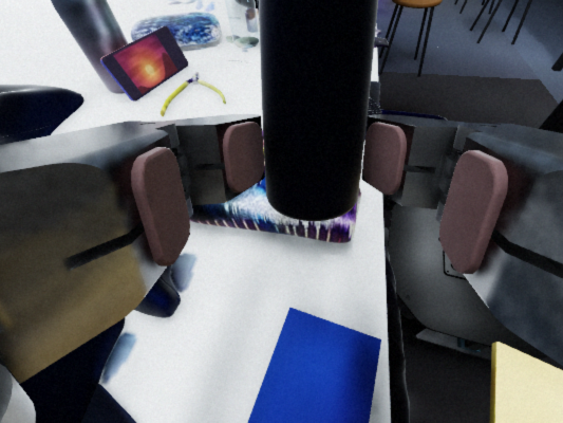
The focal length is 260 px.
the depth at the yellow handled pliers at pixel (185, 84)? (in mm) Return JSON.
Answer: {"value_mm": 531}
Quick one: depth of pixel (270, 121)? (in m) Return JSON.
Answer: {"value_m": 0.119}
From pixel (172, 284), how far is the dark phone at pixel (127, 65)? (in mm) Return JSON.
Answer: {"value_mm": 441}
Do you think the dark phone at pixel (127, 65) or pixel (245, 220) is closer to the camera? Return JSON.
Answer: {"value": "pixel (245, 220)"}
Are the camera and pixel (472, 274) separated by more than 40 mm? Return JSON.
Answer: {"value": true}
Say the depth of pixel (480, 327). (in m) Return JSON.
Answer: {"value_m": 0.652}
